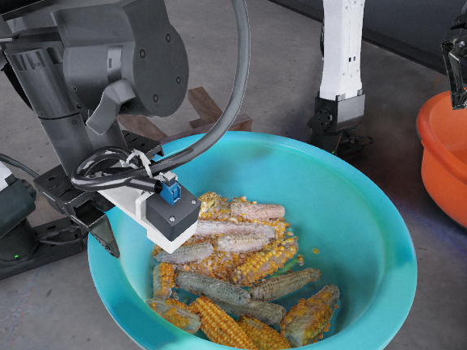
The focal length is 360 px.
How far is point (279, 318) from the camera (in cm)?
49.6
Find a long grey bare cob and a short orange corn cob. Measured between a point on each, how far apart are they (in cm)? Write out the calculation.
Long grey bare cob: pixel (222, 288), depth: about 49.6 cm
Short orange corn cob: pixel (164, 283), depth: about 52.6 cm
Gap across the image: about 8.4 cm
Depth gap = 52.6 - 49.6 = 3.0 cm
Distance = sqrt(gap across the image^2 + depth gap^2) = sqrt(8.4^2 + 3.0^2) = 8.9 cm
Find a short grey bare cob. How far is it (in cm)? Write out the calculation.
Pixel: (204, 251)
Edge pixels: (155, 259), (213, 249)
Apparent size = sqrt((213 - 155)^2 + (259 - 249)^2) = 59 px
Physical size: about 9.2 cm
Depth = focal length * physical size / apparent size = 360 * 9.2 / 59 = 56.1 cm
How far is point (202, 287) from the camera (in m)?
0.512
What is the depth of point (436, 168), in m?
0.655
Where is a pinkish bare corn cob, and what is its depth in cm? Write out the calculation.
Pixel: (254, 208)
Edge pixels: (241, 212), (285, 212)
Apparent size = 285 - 241 = 44 px
Physical size: about 8.0 cm
Depth = focal length * physical size / apparent size = 360 * 8.0 / 44 = 65.5 cm
